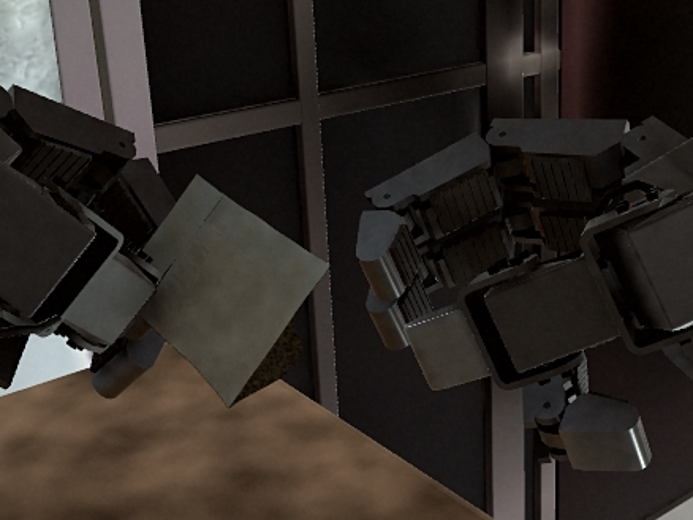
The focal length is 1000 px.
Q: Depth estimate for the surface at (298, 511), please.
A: 43.8 cm
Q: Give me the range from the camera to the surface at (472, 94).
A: 95.8 cm
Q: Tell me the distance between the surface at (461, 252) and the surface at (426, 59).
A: 53.7 cm
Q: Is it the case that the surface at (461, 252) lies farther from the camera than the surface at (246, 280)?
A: Yes
